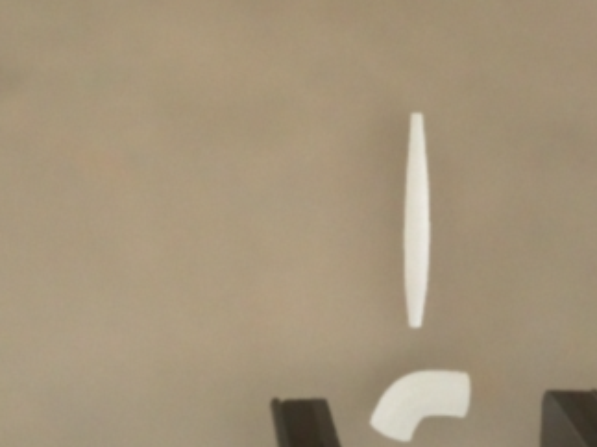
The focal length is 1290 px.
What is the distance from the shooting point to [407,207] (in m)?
0.172

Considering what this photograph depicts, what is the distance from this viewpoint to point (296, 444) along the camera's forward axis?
147 mm

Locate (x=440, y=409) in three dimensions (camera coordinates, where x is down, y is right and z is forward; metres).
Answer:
(0.025, 0.019, 0.175)

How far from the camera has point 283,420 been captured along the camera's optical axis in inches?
6.07

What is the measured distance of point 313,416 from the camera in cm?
15.4

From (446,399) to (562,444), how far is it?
0.022 meters

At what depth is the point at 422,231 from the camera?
0.172 m

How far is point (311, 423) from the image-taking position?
152 millimetres

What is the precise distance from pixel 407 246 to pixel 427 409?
2.2 cm

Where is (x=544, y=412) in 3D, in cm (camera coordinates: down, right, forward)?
(2.4, 3.0, 16.4)

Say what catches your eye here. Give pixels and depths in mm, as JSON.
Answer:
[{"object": "white curved tube", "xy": [418, 388], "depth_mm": 175}]

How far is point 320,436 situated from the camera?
0.149 metres

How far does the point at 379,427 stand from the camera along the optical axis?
0.578 ft

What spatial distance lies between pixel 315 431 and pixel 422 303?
0.032m
